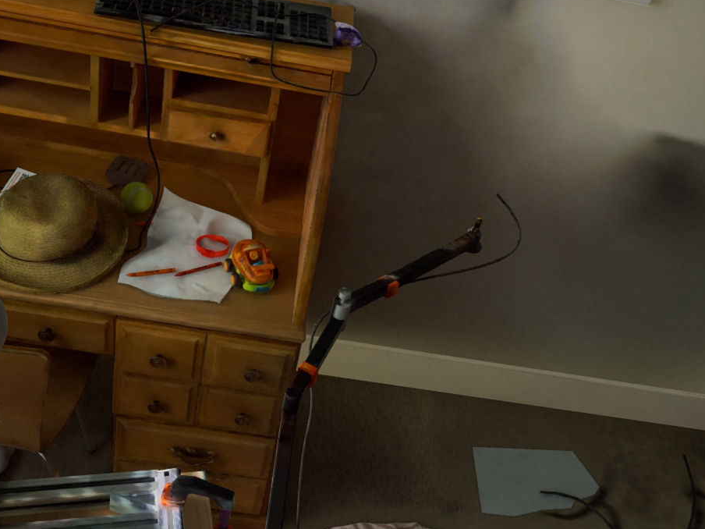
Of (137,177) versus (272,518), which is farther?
(137,177)

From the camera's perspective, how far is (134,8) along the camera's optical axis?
169.0 centimetres

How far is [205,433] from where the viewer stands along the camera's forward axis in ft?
6.493

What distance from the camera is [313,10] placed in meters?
1.819

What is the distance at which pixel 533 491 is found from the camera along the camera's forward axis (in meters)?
2.497

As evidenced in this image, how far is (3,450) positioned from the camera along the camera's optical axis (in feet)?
7.294

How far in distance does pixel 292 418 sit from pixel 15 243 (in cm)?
79.6

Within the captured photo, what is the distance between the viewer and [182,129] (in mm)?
1863

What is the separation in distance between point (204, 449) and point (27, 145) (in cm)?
78.1

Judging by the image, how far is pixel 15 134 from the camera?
202.7 cm

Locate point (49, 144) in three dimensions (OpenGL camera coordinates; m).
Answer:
(-0.675, 0.267, -2.034)

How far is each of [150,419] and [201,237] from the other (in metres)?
0.415

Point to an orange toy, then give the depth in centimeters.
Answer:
(253, 277), 179.1 centimeters

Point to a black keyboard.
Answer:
(157, 8)

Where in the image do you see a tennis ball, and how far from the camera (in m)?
[132, 199], 1.887 m

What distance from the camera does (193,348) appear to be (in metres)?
1.780

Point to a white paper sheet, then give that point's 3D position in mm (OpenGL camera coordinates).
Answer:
[177,250], at (-357, 28, -1863)

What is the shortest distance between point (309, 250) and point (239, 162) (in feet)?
1.606

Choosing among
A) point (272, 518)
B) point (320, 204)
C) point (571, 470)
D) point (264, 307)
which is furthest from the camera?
point (571, 470)

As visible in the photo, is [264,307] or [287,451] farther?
[264,307]

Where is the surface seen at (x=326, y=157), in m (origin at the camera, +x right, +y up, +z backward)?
(-0.048, 0.198, -1.688)
